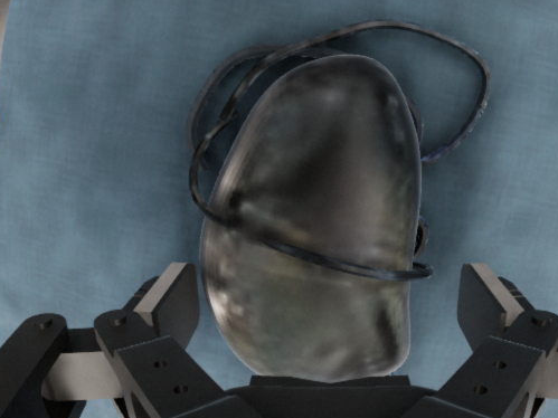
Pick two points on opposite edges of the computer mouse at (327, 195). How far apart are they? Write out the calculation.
Actual size ≈ 8.2 cm
Endpoints: (193, 154), (428, 226)
Size in the image = √((428 − 193)² + (226 − 154)²) = 246 px
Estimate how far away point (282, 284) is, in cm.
12.7
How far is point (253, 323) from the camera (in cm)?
13.2
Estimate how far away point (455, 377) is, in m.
0.074
